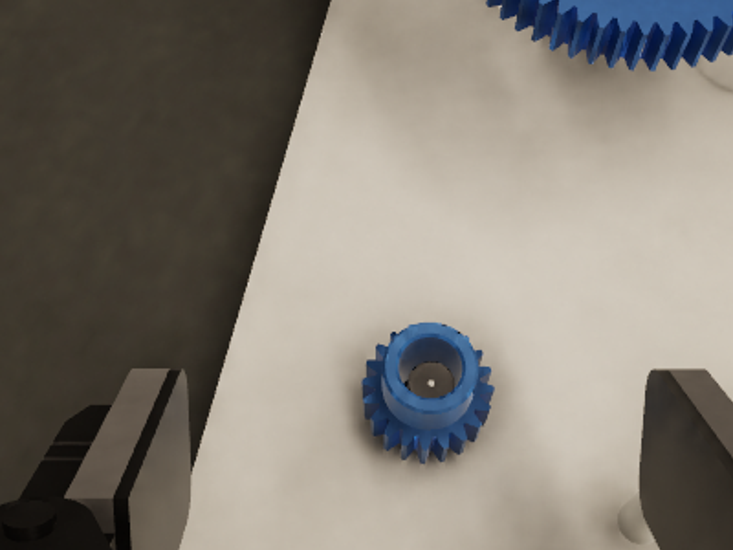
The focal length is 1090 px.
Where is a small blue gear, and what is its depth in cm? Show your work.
Pixel: (393, 369)
Endpoints: (362, 397), (494, 388)
Apparent size = √((494 - 362)² + (397 - 388)²) = 132 px
Physical size ≈ 2.2 cm
Depth = focal length · physical size / apparent size = 1090 · 2.2 / 132 = 18.2 cm
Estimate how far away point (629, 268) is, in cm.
20.4
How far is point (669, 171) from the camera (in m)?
0.21
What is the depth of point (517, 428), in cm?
19.2
